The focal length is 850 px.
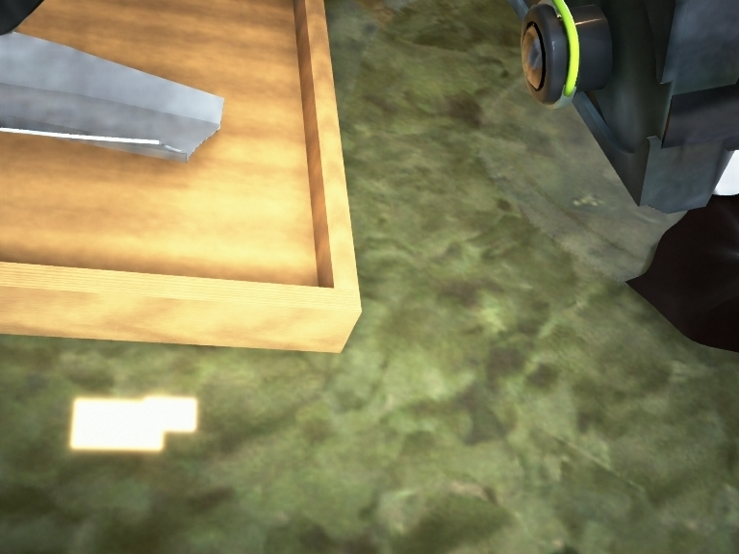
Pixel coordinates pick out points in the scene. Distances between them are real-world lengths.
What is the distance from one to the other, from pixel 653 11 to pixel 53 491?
0.621 feet

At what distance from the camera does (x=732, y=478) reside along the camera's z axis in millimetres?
299

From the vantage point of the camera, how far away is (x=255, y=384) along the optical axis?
266 mm

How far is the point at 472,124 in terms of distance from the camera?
370 mm

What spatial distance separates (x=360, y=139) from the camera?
1.129 ft

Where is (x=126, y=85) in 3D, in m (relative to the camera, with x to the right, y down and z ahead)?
(-0.088, -0.070, 0.309)

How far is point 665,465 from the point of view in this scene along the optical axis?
0.293 metres

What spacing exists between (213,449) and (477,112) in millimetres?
200

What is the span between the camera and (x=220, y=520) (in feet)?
0.780

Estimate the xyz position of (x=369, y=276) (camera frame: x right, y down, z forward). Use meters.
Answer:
(0.000, 0.000, 0.304)

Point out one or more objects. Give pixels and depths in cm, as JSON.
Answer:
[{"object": "paper", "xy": [122, 118], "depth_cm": 28.7}, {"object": "wooden tray wall", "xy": [337, 214], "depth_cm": 28.3}]

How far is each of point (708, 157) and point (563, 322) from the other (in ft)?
0.578

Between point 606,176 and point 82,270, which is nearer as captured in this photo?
point 82,270

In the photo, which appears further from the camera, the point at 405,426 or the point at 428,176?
the point at 428,176

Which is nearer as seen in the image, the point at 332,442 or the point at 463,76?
the point at 332,442

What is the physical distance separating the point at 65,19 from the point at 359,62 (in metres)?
0.121

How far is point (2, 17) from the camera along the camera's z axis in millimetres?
102

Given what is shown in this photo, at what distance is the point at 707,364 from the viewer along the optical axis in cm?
32.7
